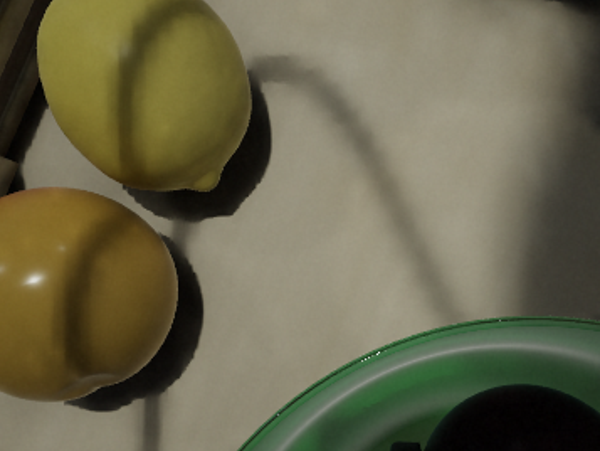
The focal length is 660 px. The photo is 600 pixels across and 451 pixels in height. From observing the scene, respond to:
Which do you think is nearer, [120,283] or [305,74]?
[120,283]

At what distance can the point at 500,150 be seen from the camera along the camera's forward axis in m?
0.209

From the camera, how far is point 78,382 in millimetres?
177

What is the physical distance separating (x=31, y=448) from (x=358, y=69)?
16.0 cm

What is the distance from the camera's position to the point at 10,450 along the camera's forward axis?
21.2cm

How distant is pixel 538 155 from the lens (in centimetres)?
20.8

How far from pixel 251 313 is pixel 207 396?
0.029 meters

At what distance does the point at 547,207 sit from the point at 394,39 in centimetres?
7.3

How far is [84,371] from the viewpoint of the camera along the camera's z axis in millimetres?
171

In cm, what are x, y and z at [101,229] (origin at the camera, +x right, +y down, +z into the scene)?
(-5.0, 0.1, 17.4)

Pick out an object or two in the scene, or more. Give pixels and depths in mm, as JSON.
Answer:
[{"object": "yellow lemon", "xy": [113, 83], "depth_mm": 170}, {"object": "yellow-orange fruit", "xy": [56, 291], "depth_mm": 163}]

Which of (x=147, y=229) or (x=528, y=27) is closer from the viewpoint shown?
(x=147, y=229)

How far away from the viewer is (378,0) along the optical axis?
220 mm

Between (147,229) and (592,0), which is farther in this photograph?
(592,0)

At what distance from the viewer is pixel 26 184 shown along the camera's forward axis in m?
0.223

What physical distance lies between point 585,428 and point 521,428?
13 mm

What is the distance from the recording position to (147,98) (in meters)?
0.170

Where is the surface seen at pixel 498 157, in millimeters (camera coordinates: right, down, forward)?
(64, -22, 209)
